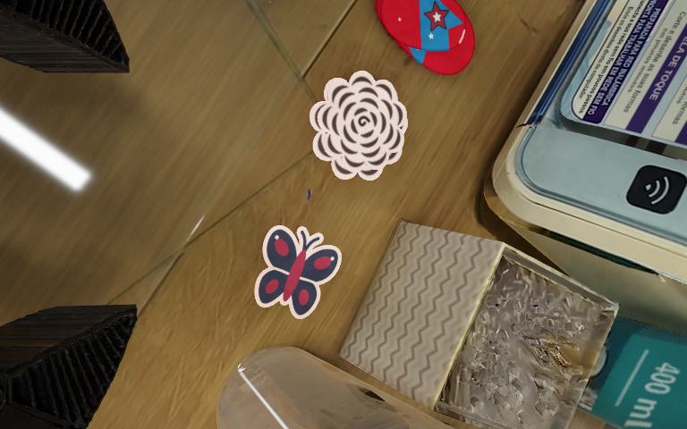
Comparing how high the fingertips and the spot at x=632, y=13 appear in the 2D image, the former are lower.
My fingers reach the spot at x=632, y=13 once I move 8.3in right, 3.6in up and 6.7in forward.
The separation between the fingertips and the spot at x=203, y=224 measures 4.7in.
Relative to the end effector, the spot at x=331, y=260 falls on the right.
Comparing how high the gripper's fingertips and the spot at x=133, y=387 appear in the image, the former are higher.
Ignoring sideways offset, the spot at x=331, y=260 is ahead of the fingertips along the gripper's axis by 6.0in.
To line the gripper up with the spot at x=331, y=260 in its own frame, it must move 1.5in down.
